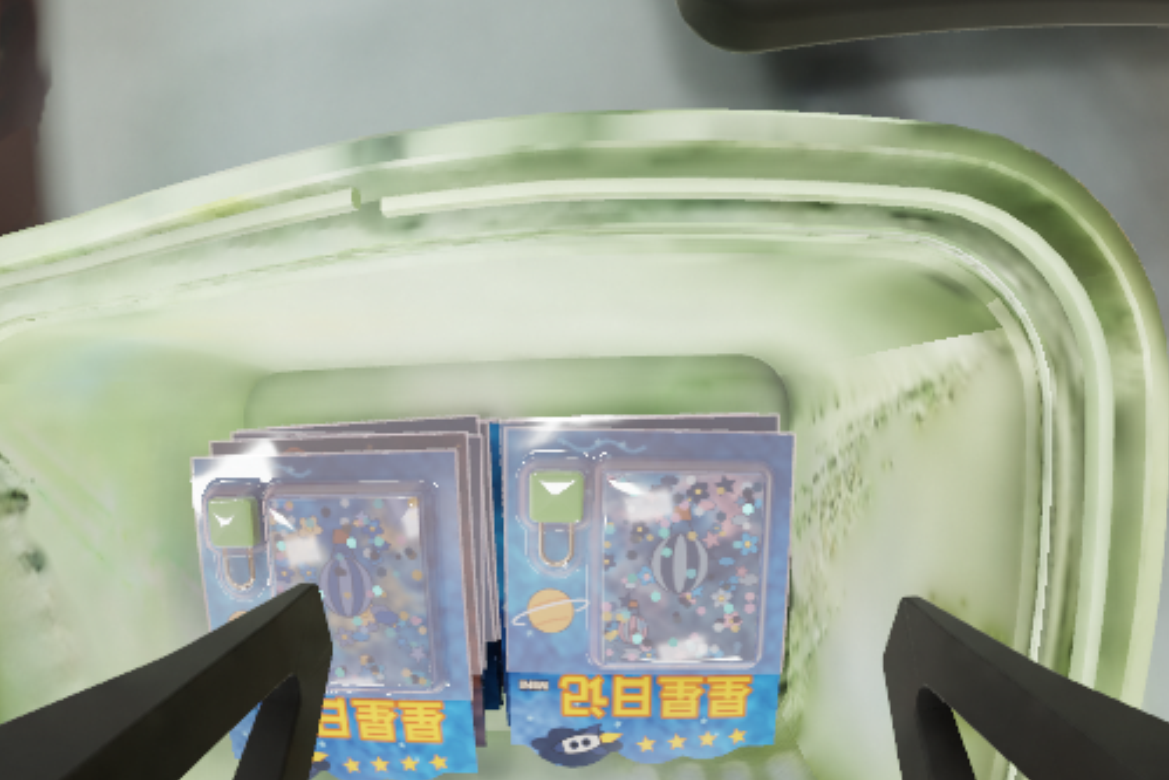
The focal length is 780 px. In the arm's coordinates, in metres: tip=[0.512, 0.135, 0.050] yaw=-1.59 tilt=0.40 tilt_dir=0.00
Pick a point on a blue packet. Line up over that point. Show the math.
Blue packet: at (657, 635)
Going straight down, the gripper lands at: (608, 494)
Gap right in the picture ≈ 0.017 m
Gap up in the picture ≈ -0.047 m
Picture right, in the arm's axes = (cos(yaw), sin(yaw)) = (cos(-1.59), sin(-1.59)) = (-0.019, -1.000)
Picture up, in the arm's axes = (-sin(yaw), cos(yaw)) = (1.000, -0.019)
Move = gap right × picture right + gap up × picture up = 0.017 × (-0.019, -1.000) + (-0.047) × (1.000, -0.019) = (-0.047, -0.016) m
Goal = tip + move = (0.512, 0.135) + (-0.047, -0.016) = (0.465, 0.119) m
Length of the move = √((-0.047)² + (-0.016)²) = 0.050 m
Lined up before the move (within 0.02 m)? 0.050 ≥ 0.02, so no
